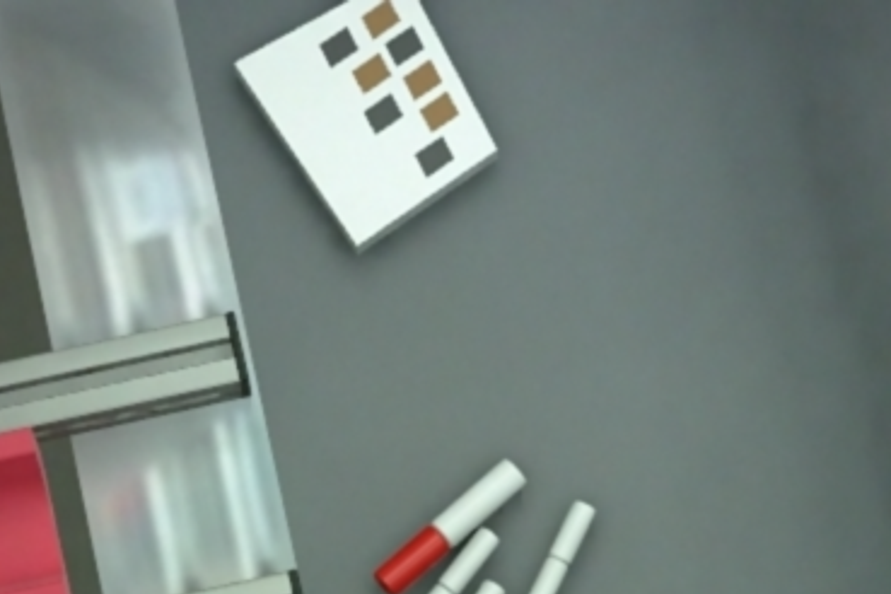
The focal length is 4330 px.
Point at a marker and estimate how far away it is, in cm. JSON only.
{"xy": [503, 479], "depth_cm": 177.4}
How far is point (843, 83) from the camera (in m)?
1.828
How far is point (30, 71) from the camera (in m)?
1.823
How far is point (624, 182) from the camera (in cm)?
181.7
